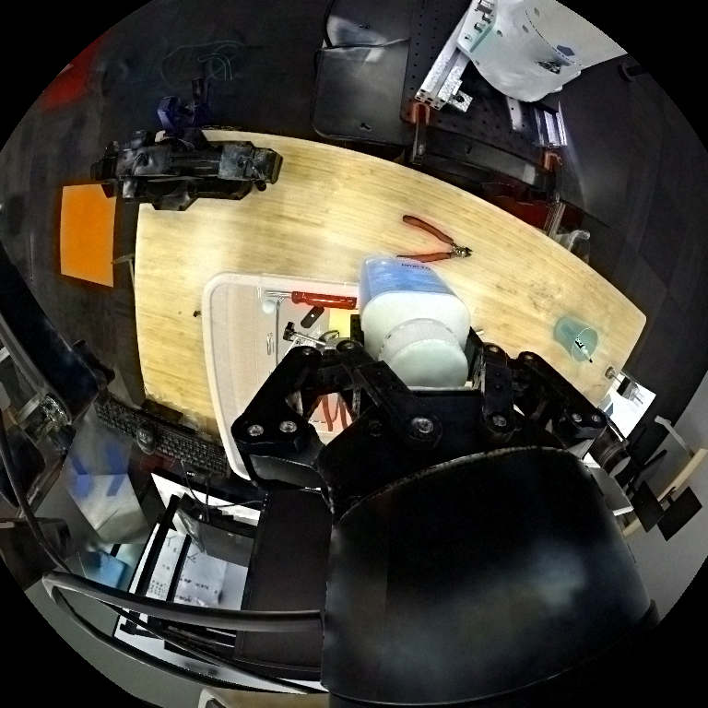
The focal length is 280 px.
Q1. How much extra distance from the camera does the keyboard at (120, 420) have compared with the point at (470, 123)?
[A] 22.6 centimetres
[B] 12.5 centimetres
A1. A

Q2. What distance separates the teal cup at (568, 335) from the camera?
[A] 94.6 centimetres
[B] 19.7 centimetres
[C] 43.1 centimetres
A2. C

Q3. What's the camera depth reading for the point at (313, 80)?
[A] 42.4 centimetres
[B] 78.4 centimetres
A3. B

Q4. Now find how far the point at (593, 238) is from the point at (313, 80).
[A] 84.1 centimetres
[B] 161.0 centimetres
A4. B

